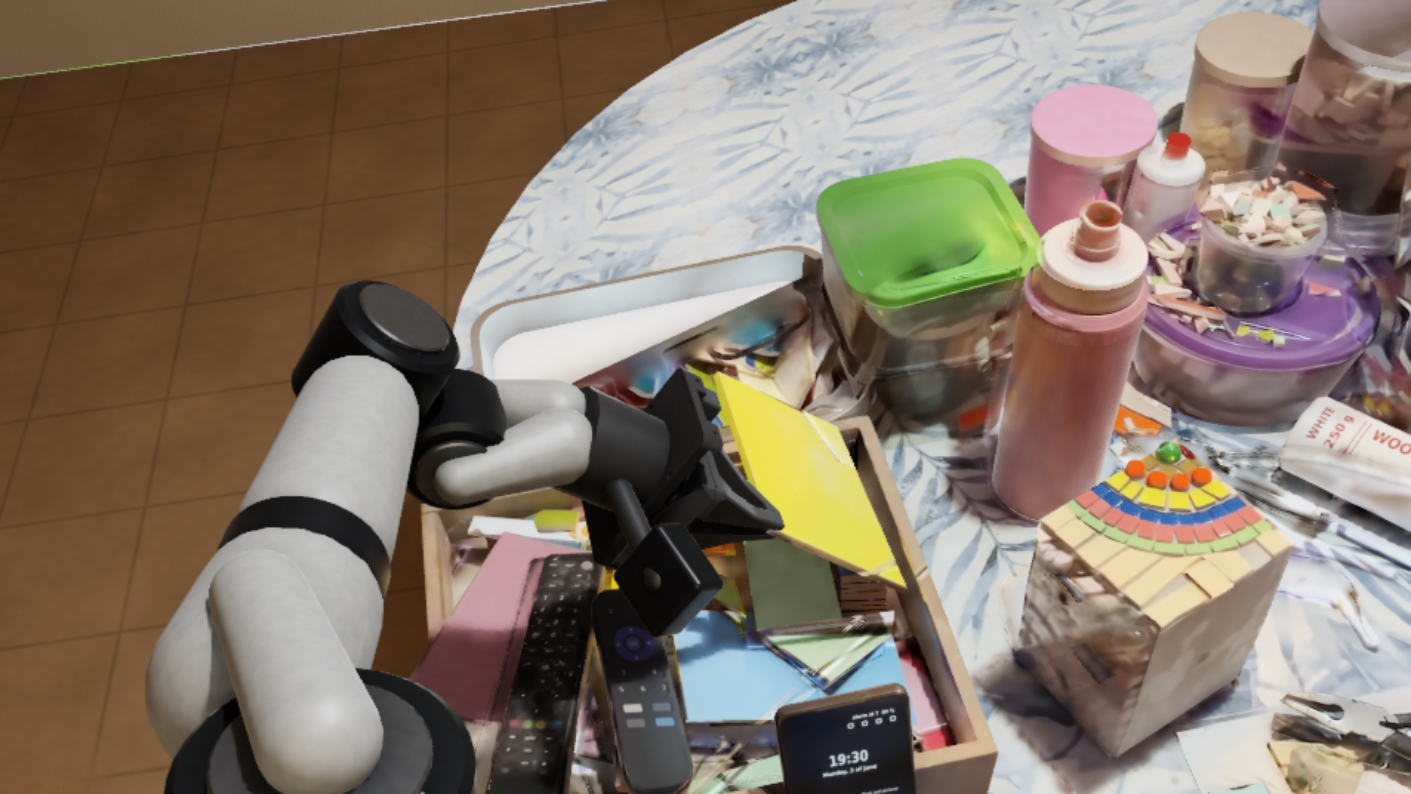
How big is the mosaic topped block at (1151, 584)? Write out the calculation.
Real size ≈ 18.5 cm
Edges: (1046, 690), (1241, 494)
Apparent size = √((1241 - 1046)² + (690 - 494)²) = 276 px
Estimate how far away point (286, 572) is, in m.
0.406
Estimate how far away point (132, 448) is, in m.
2.167
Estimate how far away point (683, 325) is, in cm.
104.0
